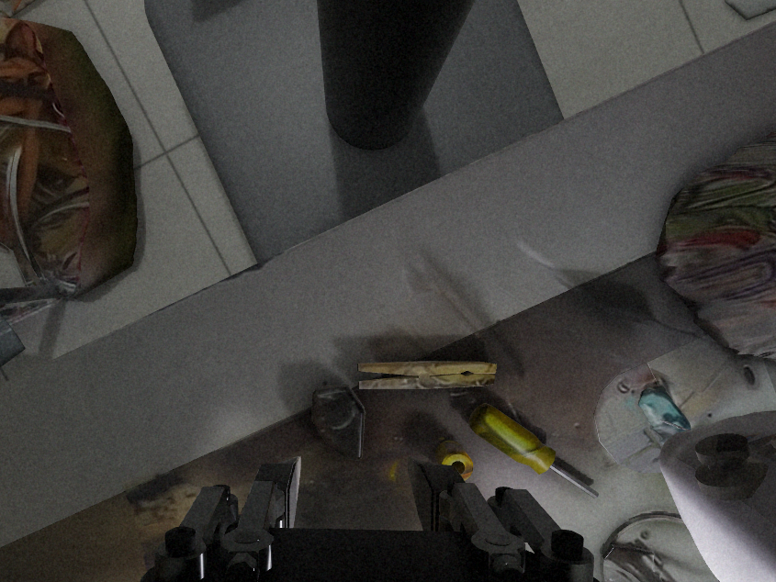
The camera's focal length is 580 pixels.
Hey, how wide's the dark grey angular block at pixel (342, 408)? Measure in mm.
I'd estimate 28 mm.
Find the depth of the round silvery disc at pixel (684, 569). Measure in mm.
Depth: 328 mm.
